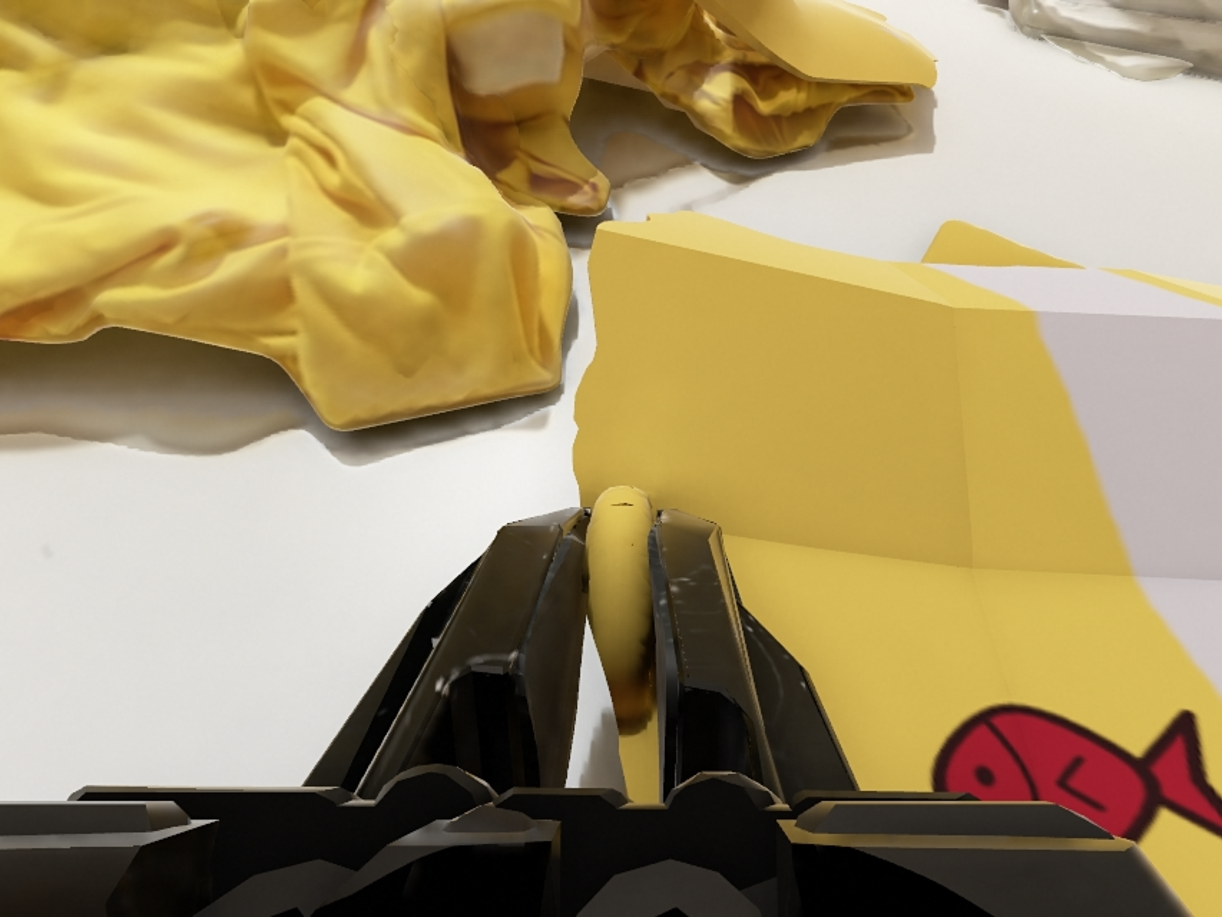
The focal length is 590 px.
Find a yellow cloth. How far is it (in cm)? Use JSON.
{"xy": [757, 89], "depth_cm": 23.6}
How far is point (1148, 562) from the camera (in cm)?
11.0
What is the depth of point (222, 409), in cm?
14.9
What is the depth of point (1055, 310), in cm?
12.7
